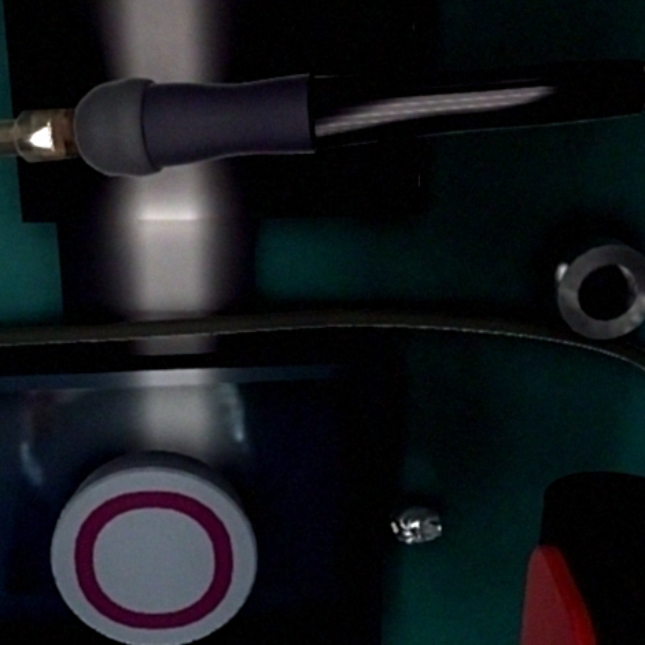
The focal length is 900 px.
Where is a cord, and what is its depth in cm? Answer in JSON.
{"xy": [228, 327], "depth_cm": 27.5}
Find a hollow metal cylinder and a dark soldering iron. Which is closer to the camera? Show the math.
Hollow metal cylinder: at (614, 280), depth ~ 27.9 cm
Dark soldering iron: at (295, 120), depth ~ 18.9 cm
Compare the depths: 18.9 < 27.9
Answer: dark soldering iron
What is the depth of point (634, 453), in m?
0.298
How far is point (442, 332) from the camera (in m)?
0.287
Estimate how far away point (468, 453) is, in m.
0.299
